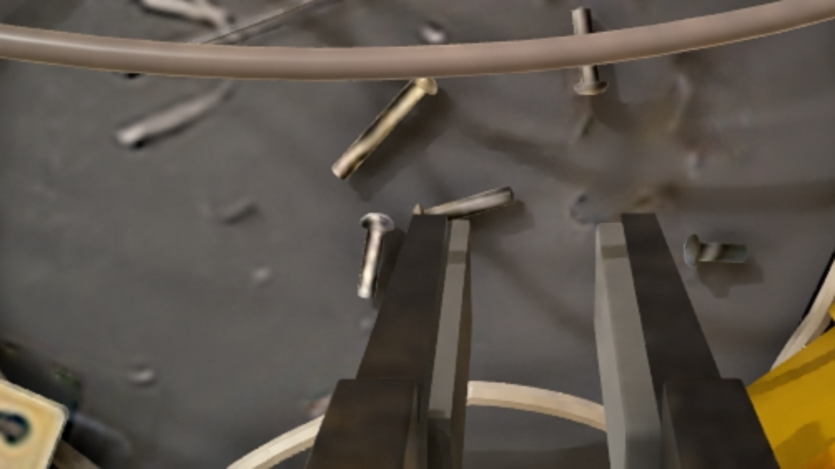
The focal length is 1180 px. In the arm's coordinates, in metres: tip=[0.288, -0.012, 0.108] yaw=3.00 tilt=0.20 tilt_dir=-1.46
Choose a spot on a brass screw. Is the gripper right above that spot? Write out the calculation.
Brass screw: pixel (386, 123)
Spot straight below the gripper: (548, 175)
Error right in the picture ≈ -0.027 m
Error up in the picture ≈ 0.010 m
Picture right, in the arm's axes = (cos(yaw), sin(yaw)) = (cos(3.00), sin(3.00)) = (-0.990, 0.141)
Picture up, in the arm's axes = (-sin(yaw), cos(yaw)) = (-0.141, -0.990)
Move = error right × picture right + error up × picture up = -0.027 × (-0.990, 0.141) + 0.010 × (-0.141, -0.990) = (0.025, -0.014) m
Goal = tip + move = (0.288, -0.012) + (0.025, -0.014) = (0.313, -0.026) m
Length of the move = √(0.025² + (-0.014)²) = 0.029 m
Lined up (within 0.02 m)? 0.029 ≥ 0.02, so no
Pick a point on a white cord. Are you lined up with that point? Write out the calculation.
White cord: pixel (591, 409)
Spot straight below the gripper: (548, 175)
Error right in the picture ≈ 0.007 m
Error up in the picture ≈ -0.036 m
Picture right, in the arm's axes = (cos(yaw), sin(yaw)) = (cos(3.00), sin(3.00)) = (-0.990, 0.141)
Picture up, in the arm's axes = (-sin(yaw), cos(yaw)) = (-0.141, -0.990)
Move = error right × picture right + error up × picture up = 0.007 × (-0.990, 0.141) + (-0.036) × (-0.141, -0.990) = (-0.002, 0.037) m
Goal = tip + move = (0.288, -0.012) + (-0.002, 0.037) = (0.286, 0.025) m
Length of the move = √((-0.002)² + 0.037²) = 0.037 m
Lined up (within 0.02 m)? 0.037 ≥ 0.02, so no
